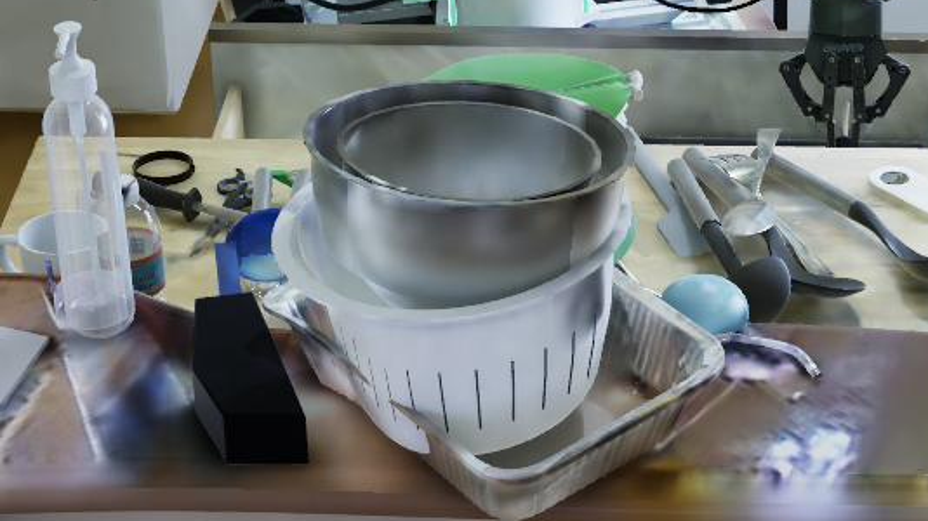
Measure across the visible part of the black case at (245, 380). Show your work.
Physical span ≈ 7.7 cm
Opposite edges: (193, 387), (288, 376)
Apparent span = √((288 - 193)² + (387 - 376)²) = 96 px
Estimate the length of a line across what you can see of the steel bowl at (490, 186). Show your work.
Physical span ≈ 22.9 cm
Opposite edges: (312, 194), (621, 194)
Apparent span = 621 - 312 = 309 px
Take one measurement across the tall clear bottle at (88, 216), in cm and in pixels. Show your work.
Physical span ≈ 5.6 cm
Opposite edges: (54, 221), (123, 213)
Apparent span = √((123 - 54)² + (221 - 213)²) = 69 px
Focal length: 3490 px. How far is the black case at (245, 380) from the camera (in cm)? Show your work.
Distance = focal length · physical span / apparent span = 3490 · 7.7 / 96 = 279.9 cm
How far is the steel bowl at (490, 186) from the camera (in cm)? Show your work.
Distance = focal length · physical span / apparent span = 3490 · 22.9 / 309 = 258.6 cm
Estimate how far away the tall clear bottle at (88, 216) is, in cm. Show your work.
Distance = focal length · physical span / apparent span = 3490 · 5.6 / 69 = 283.2 cm
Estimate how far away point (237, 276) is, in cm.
288.7
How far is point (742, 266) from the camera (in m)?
3.177
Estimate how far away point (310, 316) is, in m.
2.772
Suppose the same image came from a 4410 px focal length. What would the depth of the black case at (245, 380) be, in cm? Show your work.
Distance = focal length · physical span / apparent span = 4410 · 7.7 / 96 = 353.7 cm
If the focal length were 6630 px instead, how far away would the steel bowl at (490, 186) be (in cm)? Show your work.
Distance = focal length · physical span / apparent span = 6630 · 22.9 / 309 = 491.3 cm
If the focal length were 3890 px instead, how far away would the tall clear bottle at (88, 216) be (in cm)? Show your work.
Distance = focal length · physical span / apparent span = 3890 · 5.6 / 69 = 315.7 cm
